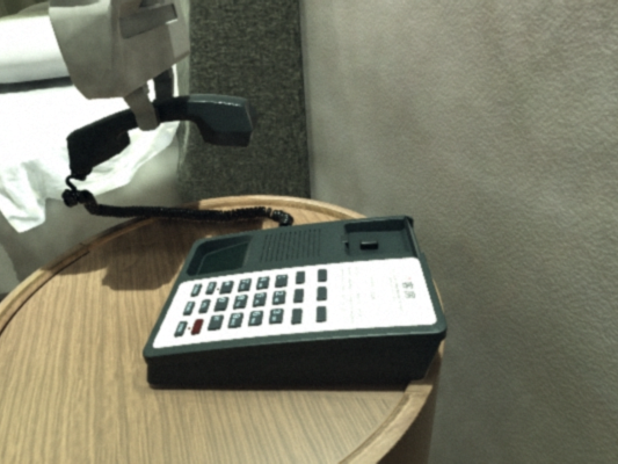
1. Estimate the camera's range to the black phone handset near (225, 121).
Approximately 425 millimetres.
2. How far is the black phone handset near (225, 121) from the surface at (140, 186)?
438 millimetres
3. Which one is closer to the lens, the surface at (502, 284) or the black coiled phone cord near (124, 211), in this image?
It looks like the surface at (502, 284) is nearer.
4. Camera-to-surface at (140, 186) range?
Maybe 799 millimetres.
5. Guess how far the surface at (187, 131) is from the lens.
781 millimetres.
